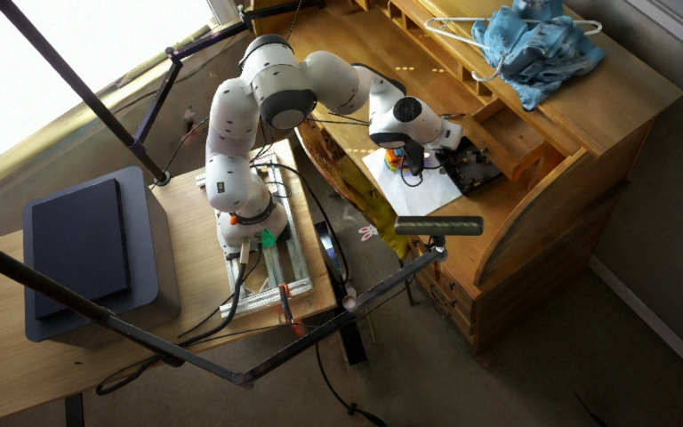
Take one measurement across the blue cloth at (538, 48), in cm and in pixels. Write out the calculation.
Actual size ≈ 24.3 cm
Edges: (503, 5), (565, 80)
Size in the image = √((565 - 503)² + (80 - 5)²) = 97 px
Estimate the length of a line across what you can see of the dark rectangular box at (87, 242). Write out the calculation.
Actual size ≈ 27.1 cm
Edges: (32, 249), (126, 238)
Size in the image = √((126 - 32)² + (249 - 238)²) = 95 px
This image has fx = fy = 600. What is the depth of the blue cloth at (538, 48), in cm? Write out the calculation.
Depth = focal length × actual size / size in the image = 600 × 24.3 / 97 = 150.3 cm
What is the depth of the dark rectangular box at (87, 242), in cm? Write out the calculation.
Depth = focal length × actual size / size in the image = 600 × 27.1 / 95 = 171.2 cm
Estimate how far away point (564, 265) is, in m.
2.061
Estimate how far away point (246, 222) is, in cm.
170.8
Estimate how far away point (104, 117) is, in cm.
168.6
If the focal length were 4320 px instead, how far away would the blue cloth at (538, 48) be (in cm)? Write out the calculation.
Depth = focal length × actual size / size in the image = 4320 × 24.3 / 97 = 1082.2 cm
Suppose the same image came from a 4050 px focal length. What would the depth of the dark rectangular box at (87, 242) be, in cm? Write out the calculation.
Depth = focal length × actual size / size in the image = 4050 × 27.1 / 95 = 1155.3 cm
